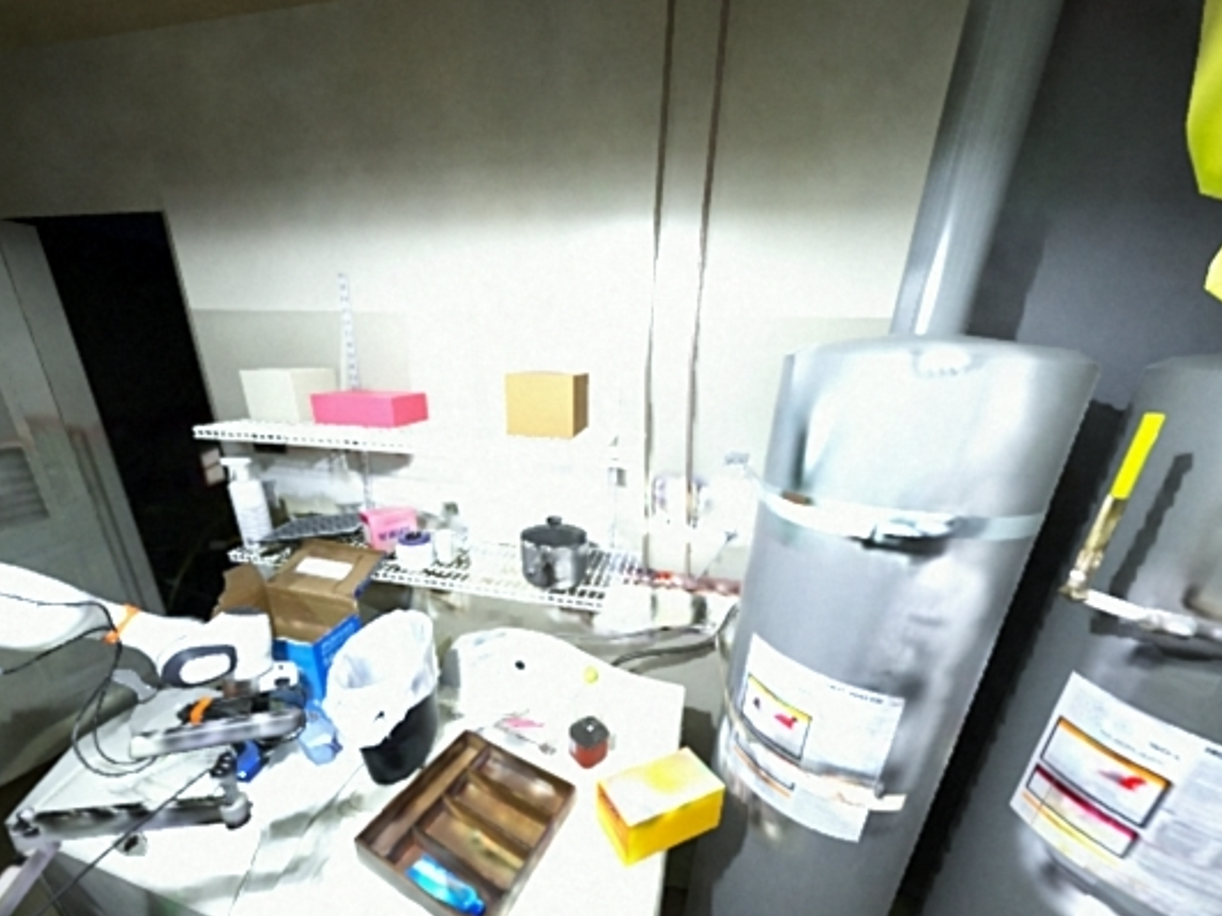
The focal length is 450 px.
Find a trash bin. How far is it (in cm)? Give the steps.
Pixel: (364, 680)
Opposite edges: (376, 621), (384, 784)
Apparent size = √((384 - 376)² + (784 - 621)²) = 163 px
Real size ≈ 35.6 cm
Depth = focal length × real size / apparent size = 450 × 35.6 / 163 = 98.3 cm
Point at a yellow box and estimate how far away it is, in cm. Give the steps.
Pixel: (640, 804)
Opposite edges: (600, 828), (713, 775)
Apparent size = √((713 - 600)² + (828 - 775)²) = 125 px
Real size ≈ 24.4 cm
Depth = focal length × real size / apparent size = 450 × 24.4 / 125 = 87.8 cm
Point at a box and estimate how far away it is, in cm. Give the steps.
Pixel: (548, 413)
Opposite edges: (504, 405), (588, 405)
Apparent size = 588 - 504 = 84 px
Real size ≈ 22.5 cm
Depth = focal length × real size / apparent size = 450 × 22.5 / 84 = 120.5 cm
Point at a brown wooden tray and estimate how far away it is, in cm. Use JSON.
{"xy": [468, 820], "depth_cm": 87.3}
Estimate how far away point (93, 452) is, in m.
1.847
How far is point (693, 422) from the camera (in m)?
1.228
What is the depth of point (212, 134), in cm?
127.3
